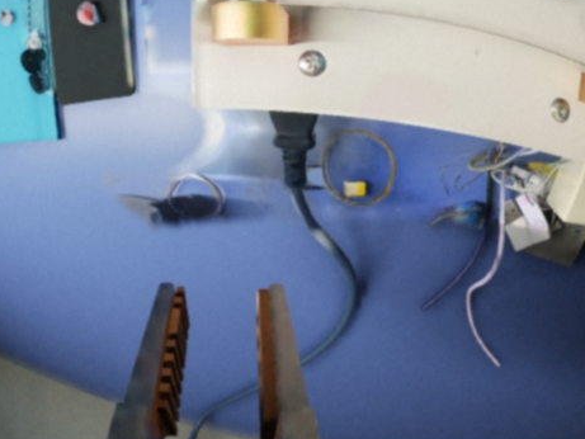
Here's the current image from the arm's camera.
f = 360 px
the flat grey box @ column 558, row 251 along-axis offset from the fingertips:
7.0 centimetres
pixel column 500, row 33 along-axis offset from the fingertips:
2.1 centimetres
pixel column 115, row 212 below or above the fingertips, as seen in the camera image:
above
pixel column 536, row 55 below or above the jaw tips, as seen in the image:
above
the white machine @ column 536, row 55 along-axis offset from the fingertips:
3.2 centimetres
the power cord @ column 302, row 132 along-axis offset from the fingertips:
8.0 centimetres
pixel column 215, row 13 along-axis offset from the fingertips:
3.6 centimetres
